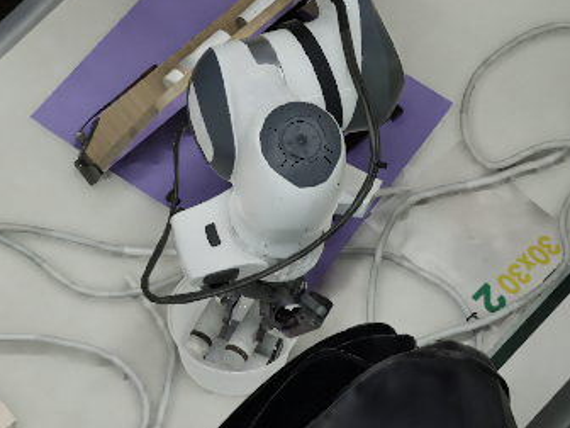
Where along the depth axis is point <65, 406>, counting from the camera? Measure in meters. 2.91
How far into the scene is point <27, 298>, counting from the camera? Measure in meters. 2.97
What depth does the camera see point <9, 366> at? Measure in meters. 2.93
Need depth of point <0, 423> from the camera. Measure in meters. 2.87
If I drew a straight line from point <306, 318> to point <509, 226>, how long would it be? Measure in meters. 0.31
